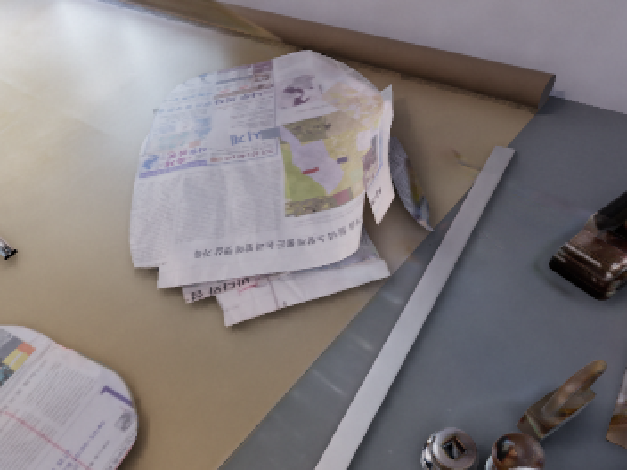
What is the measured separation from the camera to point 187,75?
2.931 ft

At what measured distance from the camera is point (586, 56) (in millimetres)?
650

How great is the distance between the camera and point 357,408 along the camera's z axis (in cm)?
38.9

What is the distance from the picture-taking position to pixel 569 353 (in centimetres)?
41.5

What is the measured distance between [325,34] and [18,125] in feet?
1.912

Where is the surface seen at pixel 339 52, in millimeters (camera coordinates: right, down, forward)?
(36, -286, 833)

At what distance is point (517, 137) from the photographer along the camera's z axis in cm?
64.8

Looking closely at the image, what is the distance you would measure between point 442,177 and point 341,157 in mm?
136

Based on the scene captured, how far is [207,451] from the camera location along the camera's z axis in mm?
376

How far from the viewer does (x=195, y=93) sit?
32.51 inches

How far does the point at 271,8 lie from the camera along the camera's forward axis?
3.122 ft

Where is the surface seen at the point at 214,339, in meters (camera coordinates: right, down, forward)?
(-0.112, 0.121, 0.466)

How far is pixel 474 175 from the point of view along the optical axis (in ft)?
1.983

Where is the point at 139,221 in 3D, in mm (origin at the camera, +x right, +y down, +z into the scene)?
(-242, -8, 606)

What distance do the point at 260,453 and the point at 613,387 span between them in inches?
12.66
